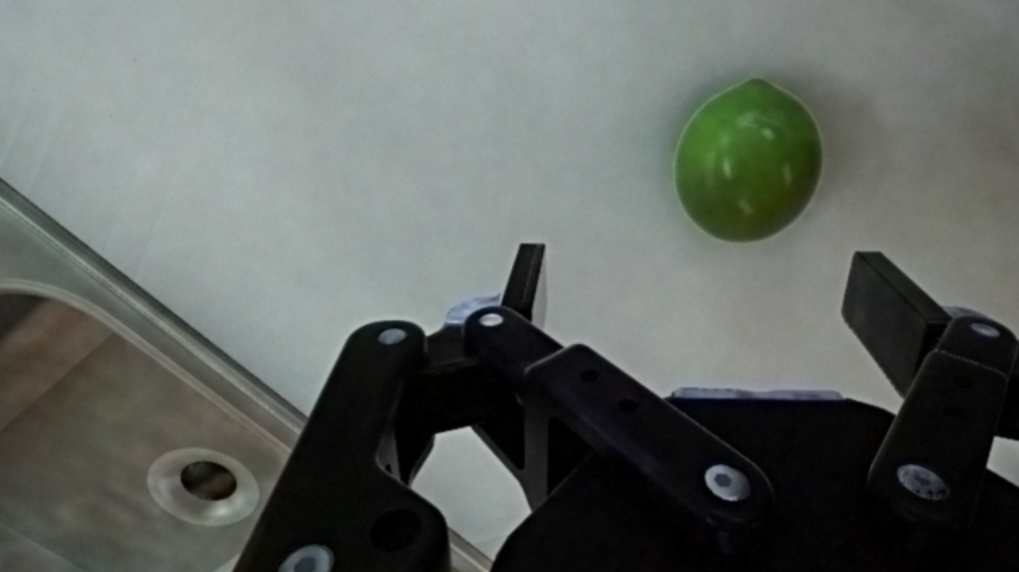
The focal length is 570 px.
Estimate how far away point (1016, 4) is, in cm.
23.5
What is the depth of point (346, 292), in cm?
27.8
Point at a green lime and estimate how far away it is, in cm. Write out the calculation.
Pixel: (769, 137)
Opposite edges: (691, 220), (806, 106)
Apparent size = √((806 − 691)² + (220 − 106)²) = 162 px
Actual size ≈ 6.0 cm
Depth = focal length × actual size ÷ apparent size = 570 × 6.0 ÷ 162 = 21.1 cm
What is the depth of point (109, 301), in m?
0.275
